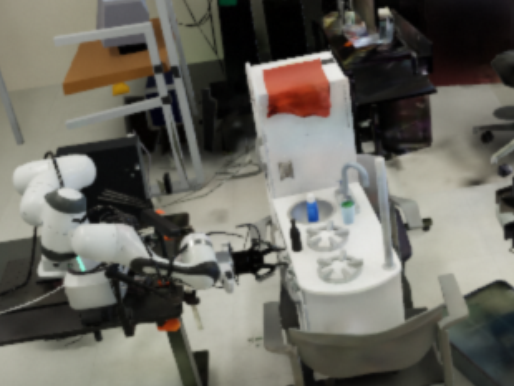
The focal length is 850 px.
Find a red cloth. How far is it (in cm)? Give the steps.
Position in the image: (290, 83)
Endpoints: (267, 94), (329, 86)
Size in the image = √((329 - 267)² + (94 - 86)²) = 63 px
Physical size ≈ 19.8 cm
Depth = focal length × physical size / size in the image = 850 × 19.8 / 63 = 267.1 cm
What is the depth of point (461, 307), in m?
2.619
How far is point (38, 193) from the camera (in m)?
2.428
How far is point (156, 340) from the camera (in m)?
3.710
